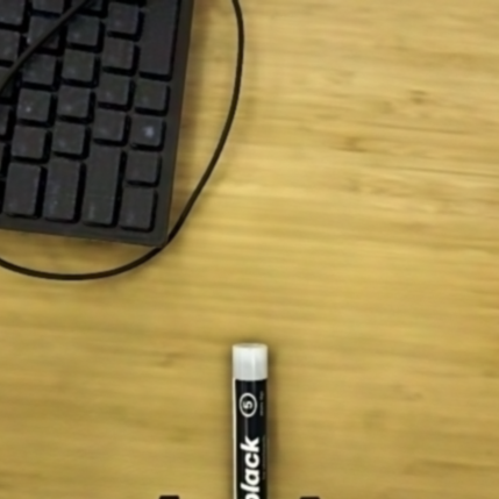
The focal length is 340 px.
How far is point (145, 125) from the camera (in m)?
0.18
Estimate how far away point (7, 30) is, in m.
0.17
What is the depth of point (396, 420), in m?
0.19
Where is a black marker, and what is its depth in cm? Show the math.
Location: (256, 461)
Edge pixels: (233, 442), (267, 442)
Apparent size = 267 - 233 = 34 px
Real size ~ 1.7 cm
Distance = focal length * real size / apparent size = 340 * 1.7 / 34 = 17.0 cm
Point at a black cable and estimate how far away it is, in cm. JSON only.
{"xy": [61, 20], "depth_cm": 17.1}
